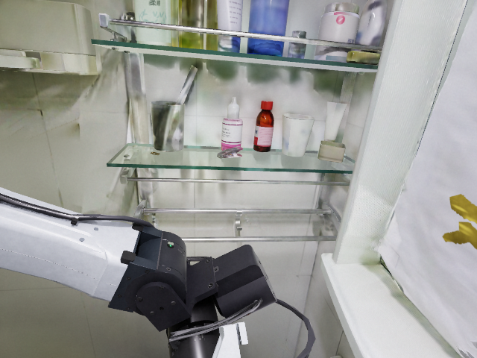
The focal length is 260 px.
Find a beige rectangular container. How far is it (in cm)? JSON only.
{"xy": [332, 153], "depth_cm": 52.3}
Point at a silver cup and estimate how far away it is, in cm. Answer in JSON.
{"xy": [167, 124], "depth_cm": 48.3}
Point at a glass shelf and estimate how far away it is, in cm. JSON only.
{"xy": [269, 162], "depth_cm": 49.9}
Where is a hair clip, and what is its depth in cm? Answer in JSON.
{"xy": [229, 151], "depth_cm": 49.9}
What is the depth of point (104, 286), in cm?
23.0
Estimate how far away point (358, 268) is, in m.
0.451
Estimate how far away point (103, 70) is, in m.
0.501
